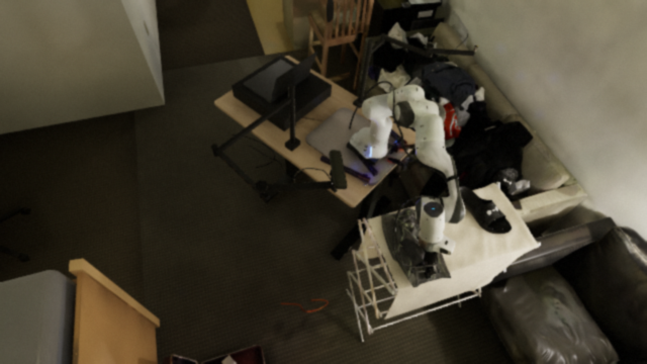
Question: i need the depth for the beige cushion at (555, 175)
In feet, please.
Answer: roughly 7.3 ft

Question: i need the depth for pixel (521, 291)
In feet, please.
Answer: roughly 7.0 ft

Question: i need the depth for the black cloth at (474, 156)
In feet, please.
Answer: roughly 8.0 ft

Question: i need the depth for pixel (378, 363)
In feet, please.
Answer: roughly 7.4 ft

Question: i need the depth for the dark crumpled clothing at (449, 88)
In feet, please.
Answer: roughly 8.6 ft

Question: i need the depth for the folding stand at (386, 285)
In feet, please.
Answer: roughly 5.0 ft

